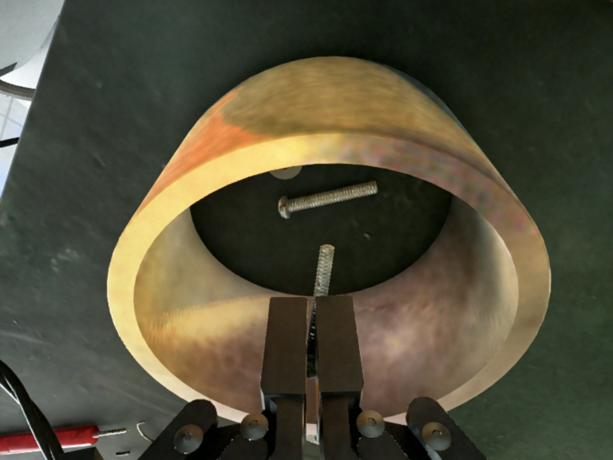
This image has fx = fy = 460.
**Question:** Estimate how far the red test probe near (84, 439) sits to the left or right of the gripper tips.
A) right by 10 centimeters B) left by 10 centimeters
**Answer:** B

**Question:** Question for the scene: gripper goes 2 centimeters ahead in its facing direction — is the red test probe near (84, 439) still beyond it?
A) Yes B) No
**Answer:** A

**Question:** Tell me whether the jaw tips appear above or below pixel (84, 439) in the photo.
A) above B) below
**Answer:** A

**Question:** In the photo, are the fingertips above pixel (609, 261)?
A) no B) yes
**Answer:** A

